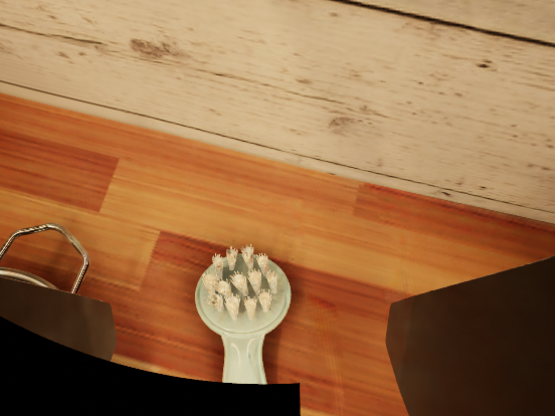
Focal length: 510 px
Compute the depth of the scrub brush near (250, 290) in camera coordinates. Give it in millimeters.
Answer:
219
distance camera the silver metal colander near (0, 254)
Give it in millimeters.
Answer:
205
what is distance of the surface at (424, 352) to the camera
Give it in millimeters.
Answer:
92
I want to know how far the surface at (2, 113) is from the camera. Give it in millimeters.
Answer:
256
